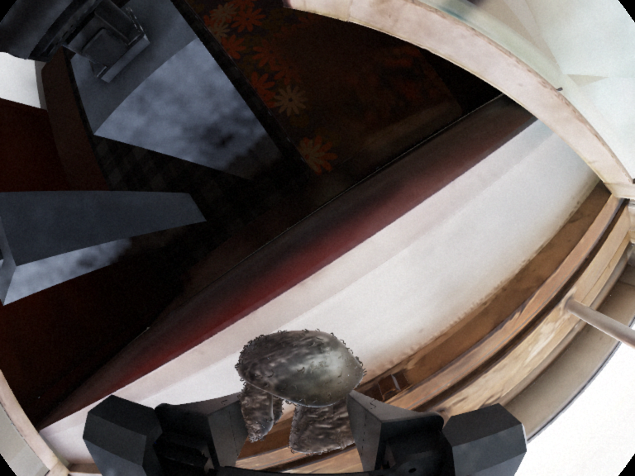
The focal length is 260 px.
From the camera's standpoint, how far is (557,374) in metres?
0.186

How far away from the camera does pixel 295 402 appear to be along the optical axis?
0.385 ft

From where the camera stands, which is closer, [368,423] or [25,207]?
[368,423]

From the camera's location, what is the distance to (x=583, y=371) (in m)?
0.160

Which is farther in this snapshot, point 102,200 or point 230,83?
point 102,200

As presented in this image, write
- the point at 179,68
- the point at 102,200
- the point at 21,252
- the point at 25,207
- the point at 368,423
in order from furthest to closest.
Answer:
the point at 102,200 > the point at 25,207 > the point at 21,252 > the point at 179,68 > the point at 368,423

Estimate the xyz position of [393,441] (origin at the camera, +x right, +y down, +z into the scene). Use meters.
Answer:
(0.031, 0.083, 0.082)

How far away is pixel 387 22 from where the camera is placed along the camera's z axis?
126 mm

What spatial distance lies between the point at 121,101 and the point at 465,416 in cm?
33.5

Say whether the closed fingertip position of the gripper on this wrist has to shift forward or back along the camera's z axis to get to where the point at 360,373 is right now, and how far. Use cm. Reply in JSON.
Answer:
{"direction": "back", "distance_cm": 1.9}

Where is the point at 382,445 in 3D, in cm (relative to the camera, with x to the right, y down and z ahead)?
(2.7, 8.7, 8.5)

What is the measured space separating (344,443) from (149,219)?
0.718 m

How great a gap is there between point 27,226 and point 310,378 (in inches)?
19.54

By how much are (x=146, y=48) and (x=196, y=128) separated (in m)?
0.163

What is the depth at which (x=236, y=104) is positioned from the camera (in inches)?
13.58

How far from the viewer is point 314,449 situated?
125mm

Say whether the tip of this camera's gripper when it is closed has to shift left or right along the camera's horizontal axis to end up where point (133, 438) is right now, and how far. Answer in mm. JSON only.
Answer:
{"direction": "left", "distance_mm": 60}

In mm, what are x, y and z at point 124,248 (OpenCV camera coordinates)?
(-489, 26, 546)

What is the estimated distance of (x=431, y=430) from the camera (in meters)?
0.085

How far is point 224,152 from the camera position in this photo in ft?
1.618

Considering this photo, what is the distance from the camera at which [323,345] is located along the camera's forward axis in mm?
133

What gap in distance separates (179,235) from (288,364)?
90.1 cm

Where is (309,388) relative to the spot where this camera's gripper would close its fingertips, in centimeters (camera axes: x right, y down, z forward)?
(0.4, -2.7, -3.5)

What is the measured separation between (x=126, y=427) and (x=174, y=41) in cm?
28.4

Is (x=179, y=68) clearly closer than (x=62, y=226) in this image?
Yes

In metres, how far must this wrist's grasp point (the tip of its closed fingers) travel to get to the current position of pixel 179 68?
0.301

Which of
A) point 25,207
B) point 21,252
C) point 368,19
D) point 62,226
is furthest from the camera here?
point 62,226
